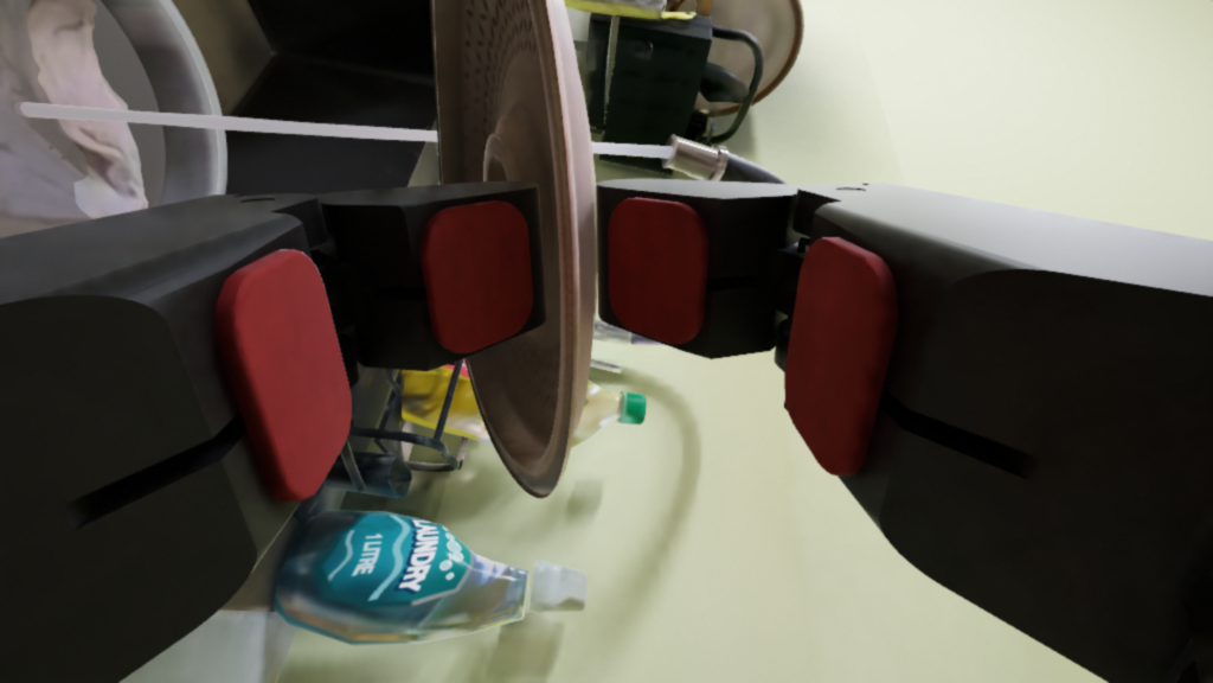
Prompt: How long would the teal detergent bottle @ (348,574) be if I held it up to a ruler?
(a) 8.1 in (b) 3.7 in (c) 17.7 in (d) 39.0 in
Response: (a) 8.1 in

